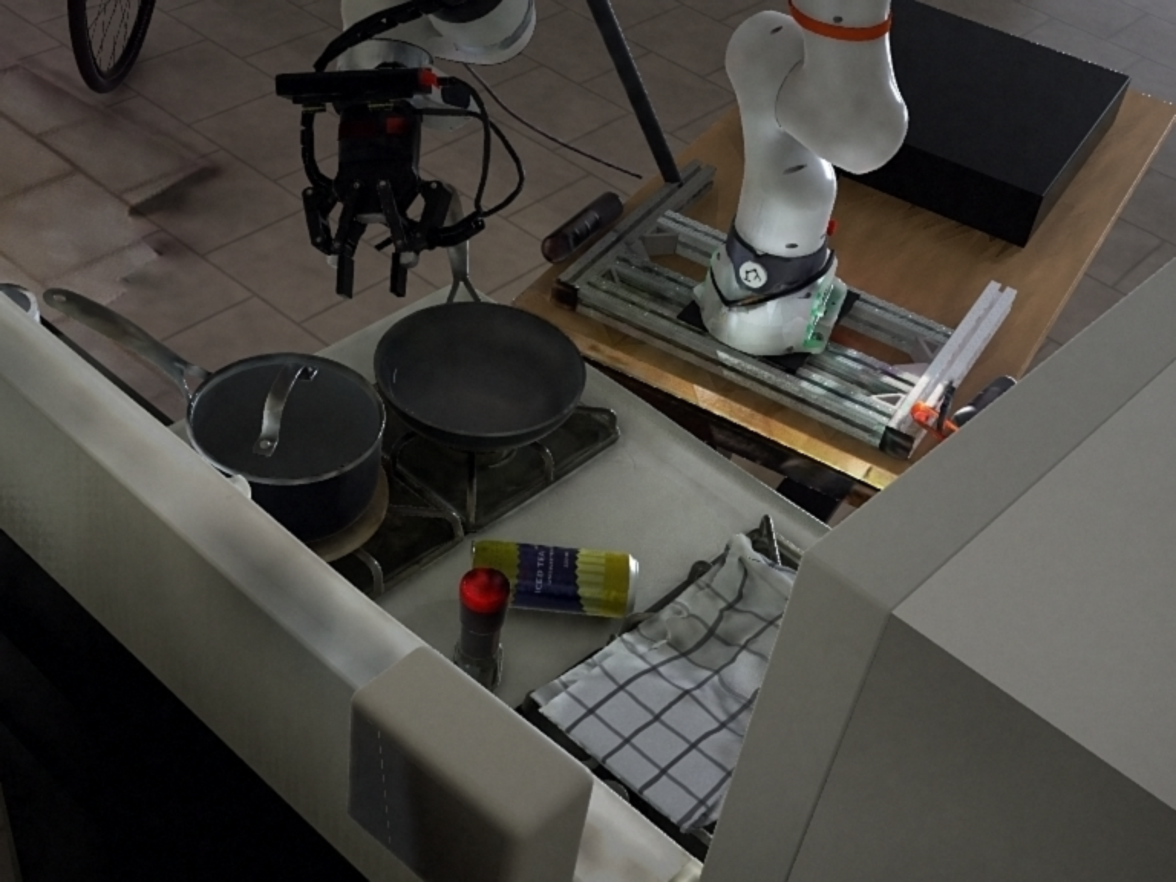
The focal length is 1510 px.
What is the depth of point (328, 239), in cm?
137.7
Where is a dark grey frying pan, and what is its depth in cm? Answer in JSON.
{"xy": [513, 375], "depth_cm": 152.6}
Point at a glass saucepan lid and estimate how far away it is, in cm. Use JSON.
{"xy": [261, 405], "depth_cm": 129.0}
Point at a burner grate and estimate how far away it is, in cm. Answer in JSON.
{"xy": [602, 420], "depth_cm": 154.7}
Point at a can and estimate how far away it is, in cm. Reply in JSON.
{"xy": [578, 574], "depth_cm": 131.3}
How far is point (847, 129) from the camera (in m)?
1.633
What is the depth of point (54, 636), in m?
1.243
